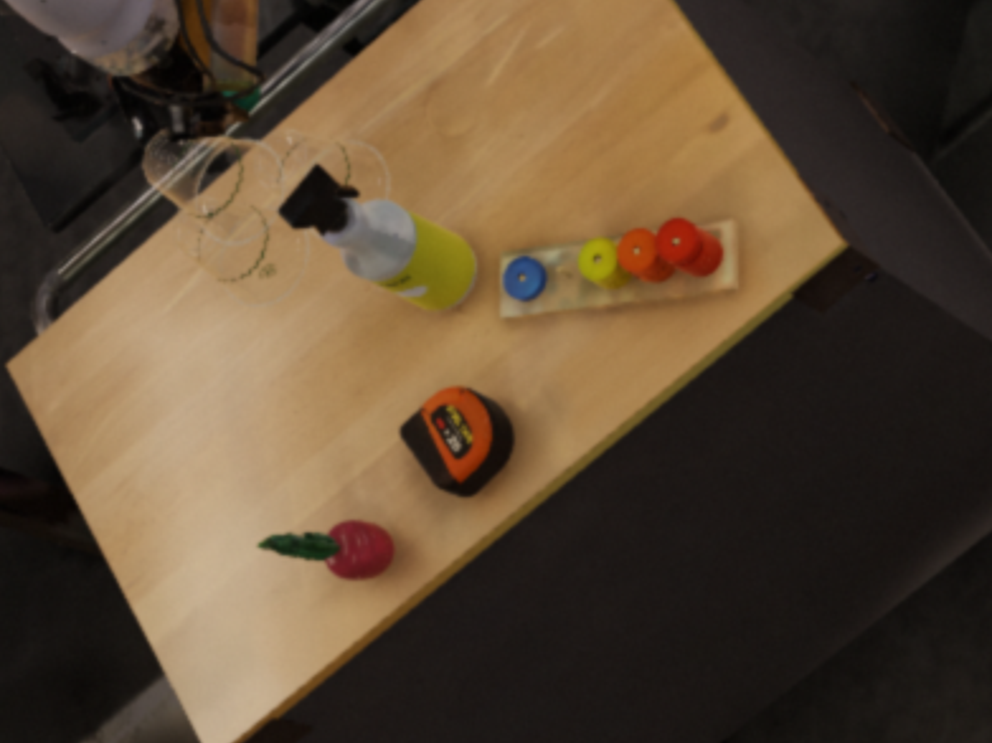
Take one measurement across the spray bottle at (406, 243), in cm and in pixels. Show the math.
Physical span ~ 6.7 cm
Edge pixels: (384, 288), (420, 217)
Span in pixels = sqrt((420 - 384)**2 + (288 - 217)**2) = 80 px
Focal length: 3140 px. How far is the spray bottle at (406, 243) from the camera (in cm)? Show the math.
Distance from the camera = focal length * physical span / span in pixels = 3140 * 6.7 / 80 = 263.0 cm
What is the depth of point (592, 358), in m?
2.621
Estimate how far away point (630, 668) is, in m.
2.995
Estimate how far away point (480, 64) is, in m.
2.760
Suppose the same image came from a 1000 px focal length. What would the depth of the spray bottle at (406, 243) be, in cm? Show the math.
Distance from the camera = focal length * physical span / span in pixels = 1000 * 6.7 / 80 = 83.8 cm
